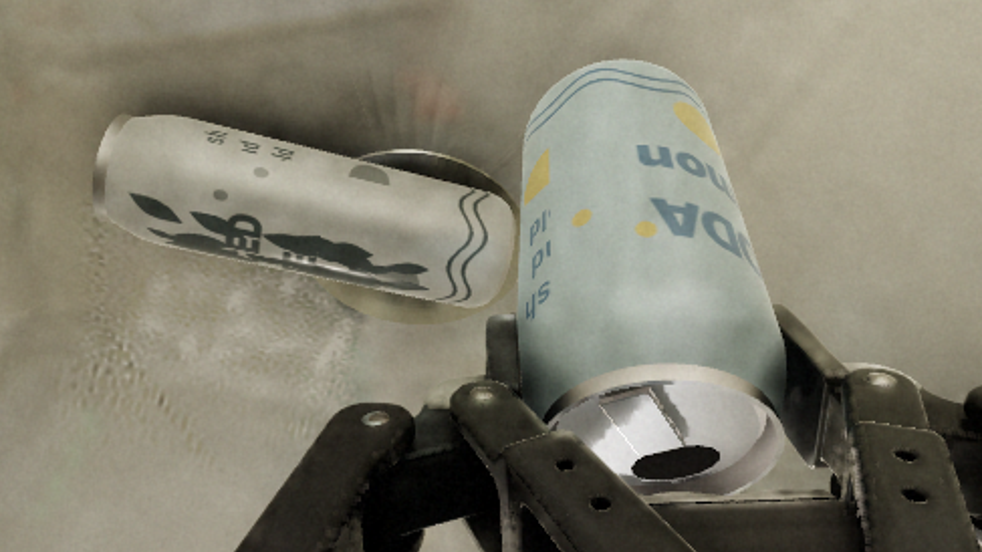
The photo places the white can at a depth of 10.5in.
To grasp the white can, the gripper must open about 2.0in.
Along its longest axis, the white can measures 6.1in.
